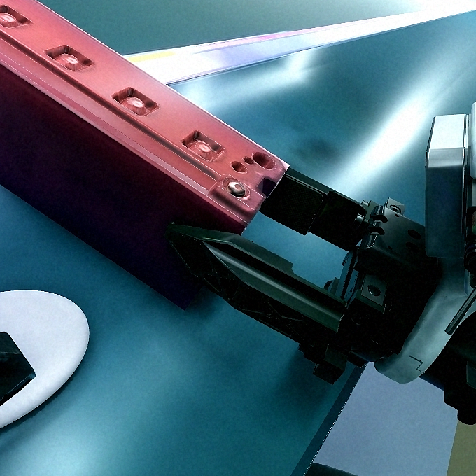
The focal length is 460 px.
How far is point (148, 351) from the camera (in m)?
0.196
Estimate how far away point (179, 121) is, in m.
0.205
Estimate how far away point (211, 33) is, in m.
0.488
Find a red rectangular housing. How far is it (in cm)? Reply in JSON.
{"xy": [33, 117], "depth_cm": 19.4}
